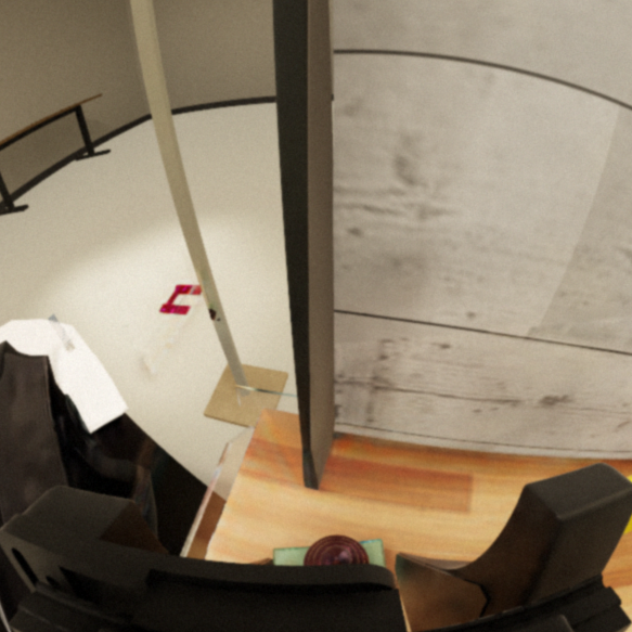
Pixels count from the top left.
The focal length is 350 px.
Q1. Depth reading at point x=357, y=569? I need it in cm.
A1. 3.1

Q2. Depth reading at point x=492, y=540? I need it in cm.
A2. 17.0

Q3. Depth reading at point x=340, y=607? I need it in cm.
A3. 2.7

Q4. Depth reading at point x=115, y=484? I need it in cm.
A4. 26.0

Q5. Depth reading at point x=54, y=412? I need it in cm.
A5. 28.7

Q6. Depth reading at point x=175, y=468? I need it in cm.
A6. 41.6

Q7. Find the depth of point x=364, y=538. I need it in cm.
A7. 18.4

